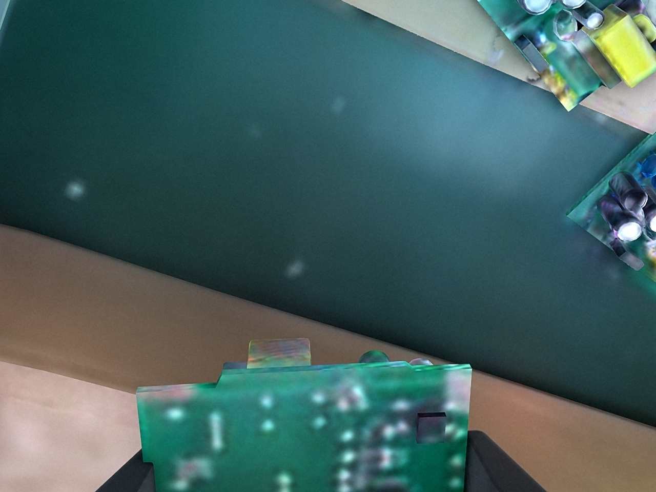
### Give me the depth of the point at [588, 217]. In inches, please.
8in

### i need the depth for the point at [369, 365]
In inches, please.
4in

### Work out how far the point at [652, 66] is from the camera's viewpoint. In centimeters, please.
18cm

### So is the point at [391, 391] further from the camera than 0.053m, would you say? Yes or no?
Yes

